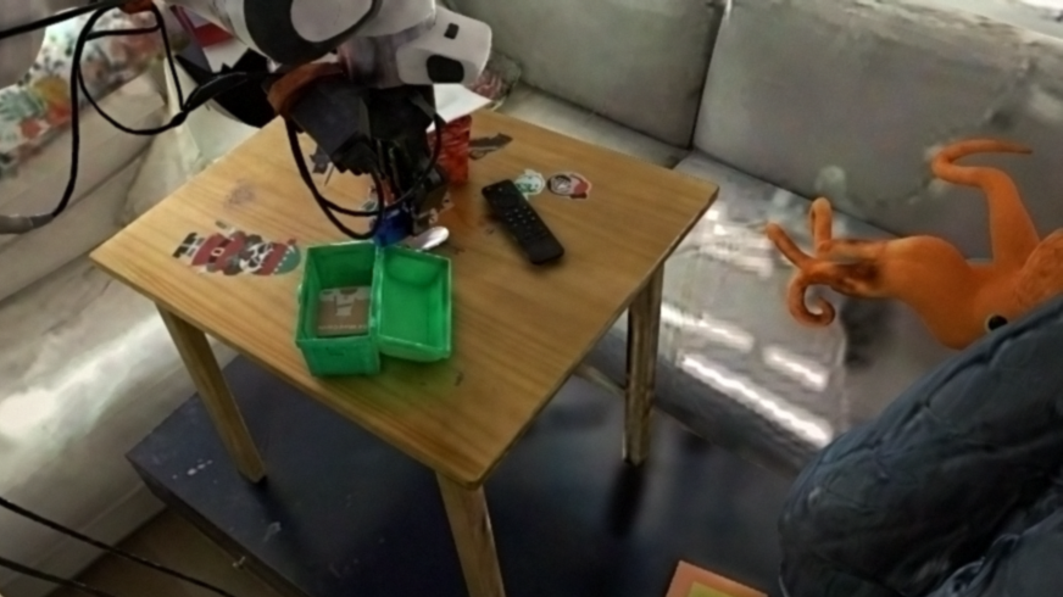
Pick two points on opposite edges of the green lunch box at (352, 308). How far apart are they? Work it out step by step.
Actual span: about 15.8 cm
Edges: (299, 308), (450, 308)
Apparent span = 450 - 299 = 151 px
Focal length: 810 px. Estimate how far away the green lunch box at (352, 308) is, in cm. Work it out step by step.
Depth = focal length * actual span / apparent span = 810 * 15.8 / 151 = 84.8 cm
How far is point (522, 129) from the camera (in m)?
1.081
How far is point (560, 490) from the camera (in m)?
1.344
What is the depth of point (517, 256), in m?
0.927
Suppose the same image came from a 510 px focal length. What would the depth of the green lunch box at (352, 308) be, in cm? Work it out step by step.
Depth = focal length * actual span / apparent span = 510 * 15.8 / 151 = 53.4 cm
